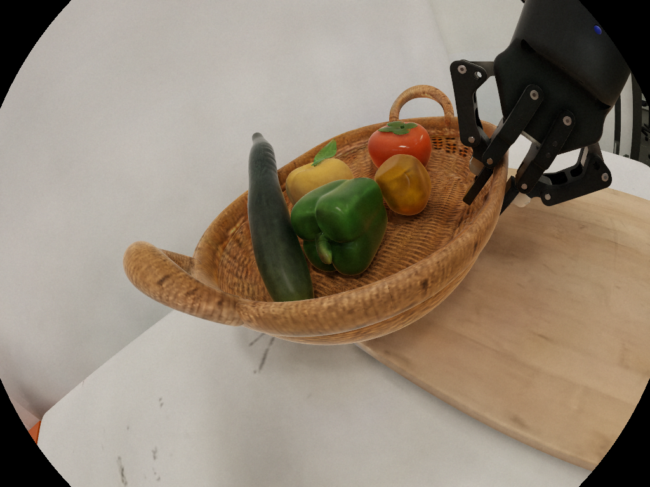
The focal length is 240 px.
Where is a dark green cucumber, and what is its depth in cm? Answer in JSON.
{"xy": [267, 229], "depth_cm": 18.6}
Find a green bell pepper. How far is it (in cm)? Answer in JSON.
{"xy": [329, 235], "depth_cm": 17.8}
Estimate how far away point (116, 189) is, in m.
0.34
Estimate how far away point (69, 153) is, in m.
0.25
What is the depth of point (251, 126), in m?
0.46
